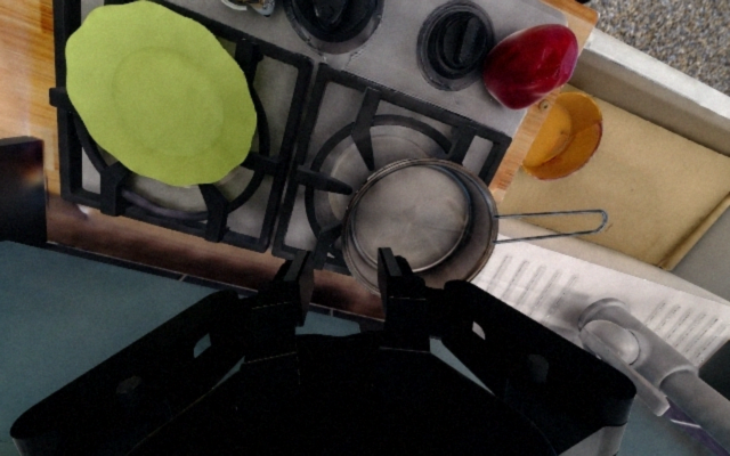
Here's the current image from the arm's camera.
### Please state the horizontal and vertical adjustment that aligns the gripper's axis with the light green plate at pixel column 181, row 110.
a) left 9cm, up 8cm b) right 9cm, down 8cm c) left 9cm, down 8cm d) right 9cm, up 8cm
a

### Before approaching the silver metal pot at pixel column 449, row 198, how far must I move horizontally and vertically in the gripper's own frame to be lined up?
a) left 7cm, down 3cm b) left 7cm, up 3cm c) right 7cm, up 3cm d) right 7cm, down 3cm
c

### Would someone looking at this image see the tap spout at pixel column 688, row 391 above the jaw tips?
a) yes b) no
b

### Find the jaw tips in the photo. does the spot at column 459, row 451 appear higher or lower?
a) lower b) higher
a

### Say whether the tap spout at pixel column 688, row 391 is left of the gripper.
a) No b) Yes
a

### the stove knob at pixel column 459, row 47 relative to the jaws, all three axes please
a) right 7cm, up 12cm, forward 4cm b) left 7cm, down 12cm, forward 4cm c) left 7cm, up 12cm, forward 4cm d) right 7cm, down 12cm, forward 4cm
a

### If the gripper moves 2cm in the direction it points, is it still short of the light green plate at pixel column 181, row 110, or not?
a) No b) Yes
b

